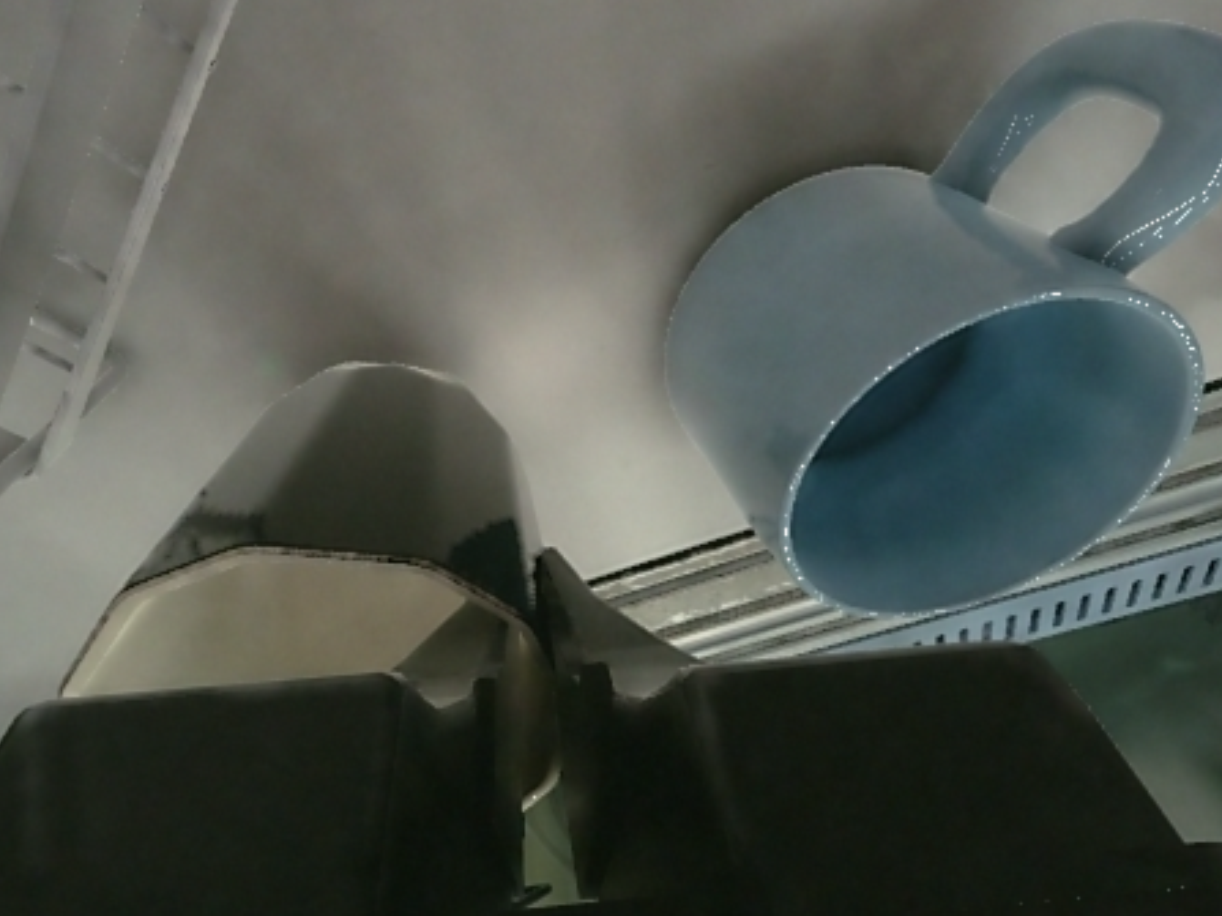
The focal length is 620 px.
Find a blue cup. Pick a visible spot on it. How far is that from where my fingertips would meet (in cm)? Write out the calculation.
Where the fingertips would meet: pixel (526, 548), depth: about 14.3 cm
Blue cup: pixel (873, 299), depth: about 12.9 cm
Ahead = object depth - fingertip depth = 12.9 - 14.3 = -1.4 cm
Right of the fingertips: about 7.2 cm
Down from the fingertips: about -5.3 cm
Distance = sqrt(ahead^2 + right^2 + down^2) = sqrt((-1.4)^2 + 7.2^2 + (-5.3)^2) = 9.0 cm
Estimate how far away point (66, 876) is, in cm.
2.7
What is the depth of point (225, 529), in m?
0.09
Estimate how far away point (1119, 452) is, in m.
0.15
